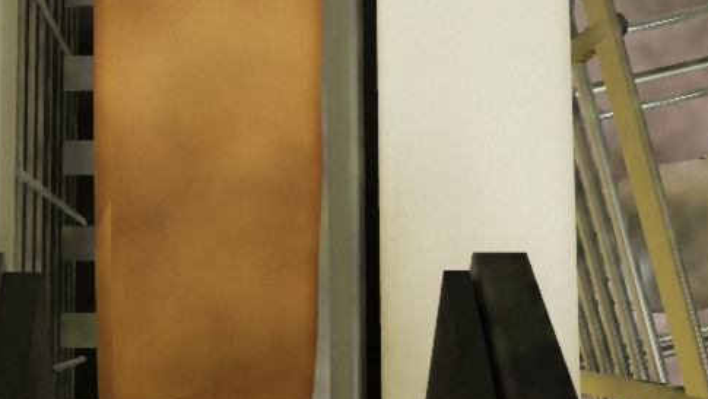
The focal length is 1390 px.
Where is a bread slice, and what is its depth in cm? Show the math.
Position in the image: (212, 380)
Endpoints: (93, 126), (322, 126)
Size in the image = 322 − 93 = 229 px
Actual size ≈ 1.6 cm
Distance = focal length × actual size ÷ size in the image = 1390 × 1.6 ÷ 229 = 9.7 cm
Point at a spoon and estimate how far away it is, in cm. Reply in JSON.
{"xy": [704, 200], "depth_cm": 27.7}
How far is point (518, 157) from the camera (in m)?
0.145
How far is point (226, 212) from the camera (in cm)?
9.6
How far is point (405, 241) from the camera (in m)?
0.144
